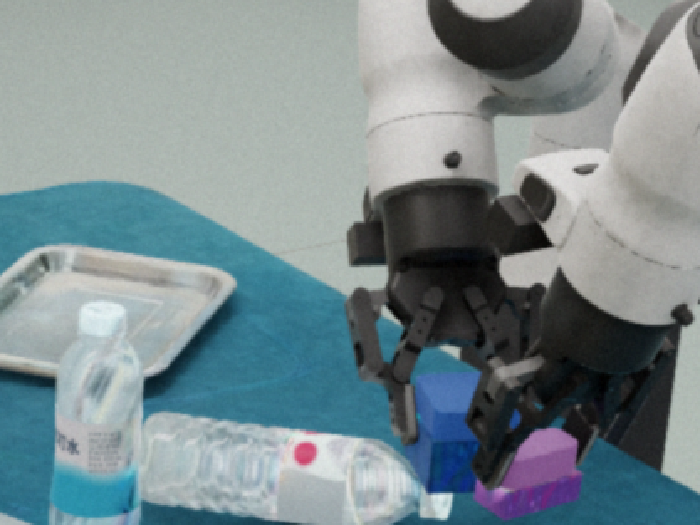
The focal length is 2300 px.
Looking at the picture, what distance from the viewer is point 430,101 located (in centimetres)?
154.7

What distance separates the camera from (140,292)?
197.1cm

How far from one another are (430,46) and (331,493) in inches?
12.23

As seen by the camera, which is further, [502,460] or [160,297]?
[160,297]

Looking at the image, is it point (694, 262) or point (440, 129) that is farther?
point (440, 129)

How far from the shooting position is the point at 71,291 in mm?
1963

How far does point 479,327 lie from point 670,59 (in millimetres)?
358

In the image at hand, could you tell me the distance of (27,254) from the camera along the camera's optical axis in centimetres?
198.8

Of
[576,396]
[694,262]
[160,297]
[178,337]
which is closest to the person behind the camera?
[694,262]

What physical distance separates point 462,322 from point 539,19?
0.718 ft

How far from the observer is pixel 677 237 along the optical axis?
49.97 inches

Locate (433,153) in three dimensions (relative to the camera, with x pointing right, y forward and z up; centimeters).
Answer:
(5.6, 153.6, 7.3)

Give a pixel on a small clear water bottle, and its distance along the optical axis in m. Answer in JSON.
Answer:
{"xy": [93, 426], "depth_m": 1.485}

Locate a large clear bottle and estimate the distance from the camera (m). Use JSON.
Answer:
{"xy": [319, 487], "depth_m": 1.558}

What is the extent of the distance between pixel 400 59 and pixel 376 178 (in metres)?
0.082

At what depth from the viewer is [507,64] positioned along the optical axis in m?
1.467

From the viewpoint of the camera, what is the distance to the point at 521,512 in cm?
142.6

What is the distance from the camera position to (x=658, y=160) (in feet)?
4.076

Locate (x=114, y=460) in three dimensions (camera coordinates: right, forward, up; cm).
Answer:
(-15.3, 149.8, -12.9)
